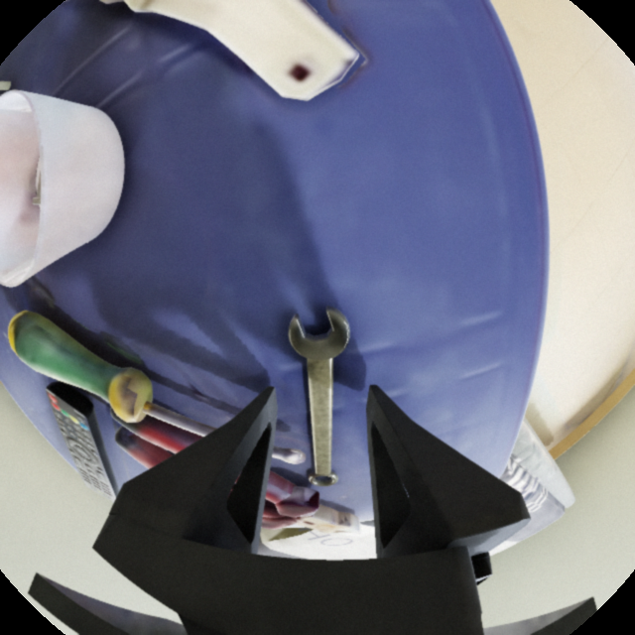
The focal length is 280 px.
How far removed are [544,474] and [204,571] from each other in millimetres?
1006

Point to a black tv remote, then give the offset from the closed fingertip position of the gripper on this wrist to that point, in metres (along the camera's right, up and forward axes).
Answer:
(78, 412), offset (-0.147, -0.024, 0.006)

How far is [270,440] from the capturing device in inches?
3.96

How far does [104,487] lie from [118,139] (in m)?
0.275

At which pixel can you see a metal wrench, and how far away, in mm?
(320, 396), 113 mm

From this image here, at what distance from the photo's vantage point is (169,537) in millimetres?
33

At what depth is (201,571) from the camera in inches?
1.17

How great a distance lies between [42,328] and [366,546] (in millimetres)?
879

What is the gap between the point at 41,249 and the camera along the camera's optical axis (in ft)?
0.159

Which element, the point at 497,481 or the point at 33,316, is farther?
the point at 33,316

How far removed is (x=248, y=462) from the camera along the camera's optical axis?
9.3 cm

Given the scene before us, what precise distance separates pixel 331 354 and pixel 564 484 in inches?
51.86

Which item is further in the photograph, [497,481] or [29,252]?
[29,252]

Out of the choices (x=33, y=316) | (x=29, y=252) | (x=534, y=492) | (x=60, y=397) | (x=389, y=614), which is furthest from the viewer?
(x=534, y=492)

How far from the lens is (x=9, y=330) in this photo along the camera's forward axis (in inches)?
3.26

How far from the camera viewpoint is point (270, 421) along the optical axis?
0.333 feet

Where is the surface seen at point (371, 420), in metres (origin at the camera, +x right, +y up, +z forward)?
(0.021, -0.039, 0.100)

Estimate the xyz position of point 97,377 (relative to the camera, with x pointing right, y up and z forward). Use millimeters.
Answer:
(-102, -28, 99)

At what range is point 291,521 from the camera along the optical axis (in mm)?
153

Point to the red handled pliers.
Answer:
(298, 509)
